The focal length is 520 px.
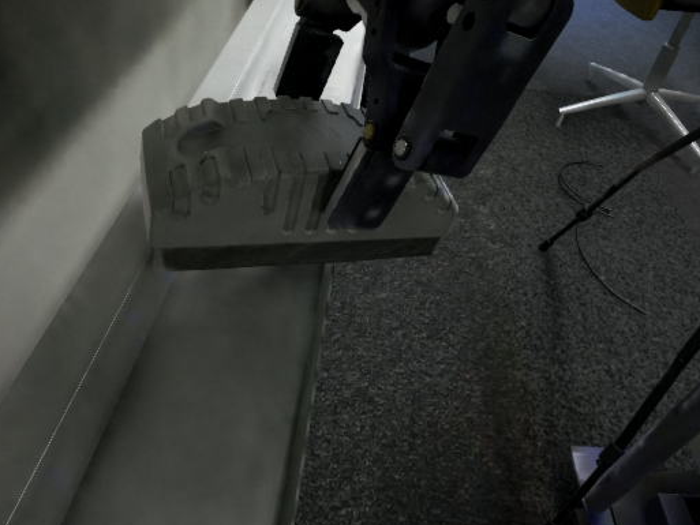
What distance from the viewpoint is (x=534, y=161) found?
60.61 inches

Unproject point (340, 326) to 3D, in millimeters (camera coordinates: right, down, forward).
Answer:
(-19, 130, 1062)

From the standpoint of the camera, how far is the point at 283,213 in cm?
21.0

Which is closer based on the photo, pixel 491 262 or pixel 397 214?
pixel 397 214

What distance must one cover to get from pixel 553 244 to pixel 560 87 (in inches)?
35.28

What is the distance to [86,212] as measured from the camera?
2.408 feet

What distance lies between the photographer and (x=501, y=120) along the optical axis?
0.151 m

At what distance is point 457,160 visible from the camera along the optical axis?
0.157 m

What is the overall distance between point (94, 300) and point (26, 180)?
1.608 ft

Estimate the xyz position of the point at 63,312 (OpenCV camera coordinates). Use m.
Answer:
(-0.107, 0.019, 0.197)

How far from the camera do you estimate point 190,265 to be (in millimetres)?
216

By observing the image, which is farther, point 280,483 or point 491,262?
point 491,262

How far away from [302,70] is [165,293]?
0.121 m

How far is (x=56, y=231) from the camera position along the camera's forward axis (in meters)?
0.668

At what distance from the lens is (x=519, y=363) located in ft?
3.373

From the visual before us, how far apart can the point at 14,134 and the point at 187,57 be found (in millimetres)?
549

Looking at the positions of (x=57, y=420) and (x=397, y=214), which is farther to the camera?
(x=397, y=214)
